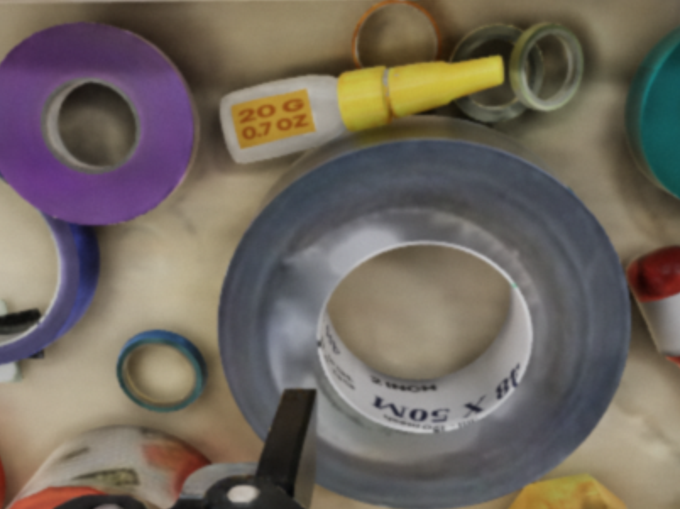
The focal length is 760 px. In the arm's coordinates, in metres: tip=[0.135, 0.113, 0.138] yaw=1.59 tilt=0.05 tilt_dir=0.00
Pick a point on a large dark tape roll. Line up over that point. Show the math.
Large dark tape roll: pixel (567, 372)
Going straight down, the gripper lands at: (452, 228)
Error right in the image ~ 0.042 m
Error up in the image ~ -0.042 m
Image right, in the arm's axes = (cos(yaw), sin(yaw)) = (cos(1.59), sin(1.59)) = (-0.019, 1.000)
Image up, in the arm's axes = (-sin(yaw), cos(yaw)) = (-1.000, -0.019)
Move = error right * image right + error up * image up = 0.042 * (-0.019, 1.000) + (-0.042) * (-1.000, -0.019) = (0.041, 0.043) m
Target = tip + move = (0.135, 0.113) + (0.041, 0.043) = (0.176, 0.156) m
Distance to move = sqrt(0.041**2 + 0.043**2) = 0.059 m
Lined up before the move (within 0.02 m)? 0.059 >= 0.02, so no
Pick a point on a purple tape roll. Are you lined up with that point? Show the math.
Purple tape roll: pixel (38, 58)
Going straight down, the gripper lands at: (452, 228)
Error right in the image ~ -0.153 m
Error up in the image ~ 0.063 m
Image right, in the arm's axes = (cos(yaw), sin(yaw)) = (cos(1.59), sin(1.59)) = (-0.019, 1.000)
Image up, in the arm's axes = (-sin(yaw), cos(yaw)) = (-1.000, -0.019)
Move = error right * image right + error up * image up = -0.153 * (-0.019, 1.000) + 0.063 * (-1.000, -0.019) = (-0.060, -0.154) m
Target = tip + move = (0.135, 0.113) + (-0.060, -0.154) = (0.075, -0.041) m
Distance to move = sqrt((-0.060)**2 + (-0.154)**2) = 0.165 m
Lined up (within 0.02 m)? 0.165 >= 0.02, so no
